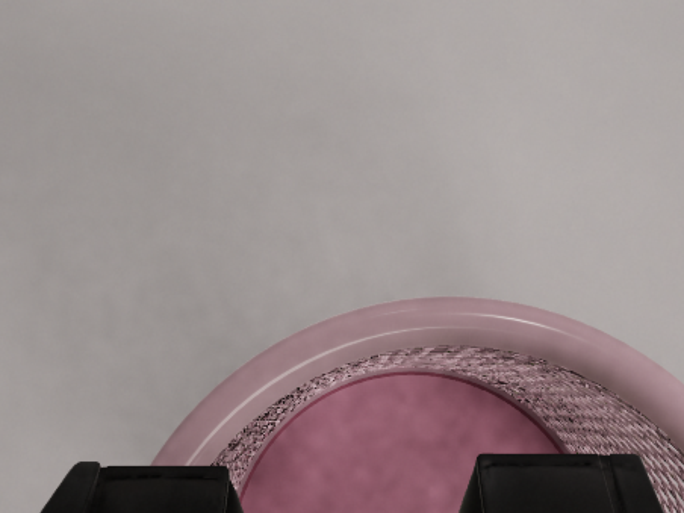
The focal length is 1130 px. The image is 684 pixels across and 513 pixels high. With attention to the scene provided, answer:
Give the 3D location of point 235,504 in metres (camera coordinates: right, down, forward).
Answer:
(-0.008, 0.018, 0.084)

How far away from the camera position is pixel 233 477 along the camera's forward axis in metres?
0.206

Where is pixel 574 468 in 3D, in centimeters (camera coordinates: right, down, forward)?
(1.7, 1.6, 8.6)

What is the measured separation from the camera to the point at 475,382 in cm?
23.1

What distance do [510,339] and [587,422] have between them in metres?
0.052

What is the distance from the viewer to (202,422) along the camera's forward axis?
0.139 m

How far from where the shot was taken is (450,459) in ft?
0.757

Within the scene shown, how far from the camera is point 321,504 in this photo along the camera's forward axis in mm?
230

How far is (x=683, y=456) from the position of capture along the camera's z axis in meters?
0.145

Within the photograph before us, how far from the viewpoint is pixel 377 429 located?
23.2 cm

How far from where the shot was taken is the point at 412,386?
0.233m

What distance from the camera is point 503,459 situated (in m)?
0.087

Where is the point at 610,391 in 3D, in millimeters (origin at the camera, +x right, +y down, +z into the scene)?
(34, 17, 142)
